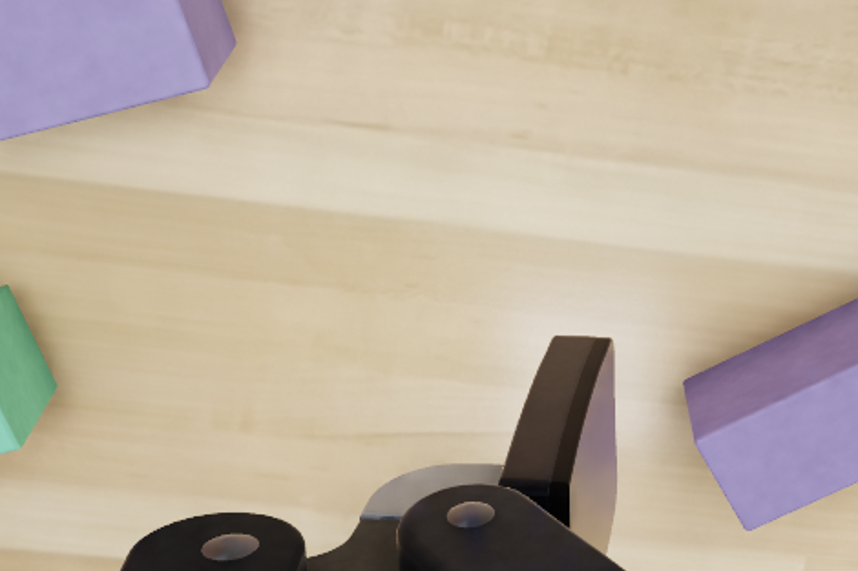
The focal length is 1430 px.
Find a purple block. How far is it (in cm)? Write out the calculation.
Pixel: (849, 382)
Edges: (786, 331), (857, 482)
Size in the image = √((857 − 786)² + (482 − 331)²) = 167 px
Real size ≈ 5.0 cm
Depth = focal length × real size / size in the image = 1430 × 5.0 / 167 = 42.8 cm
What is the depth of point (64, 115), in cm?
35.9
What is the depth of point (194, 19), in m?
0.359
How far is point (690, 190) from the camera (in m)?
0.420
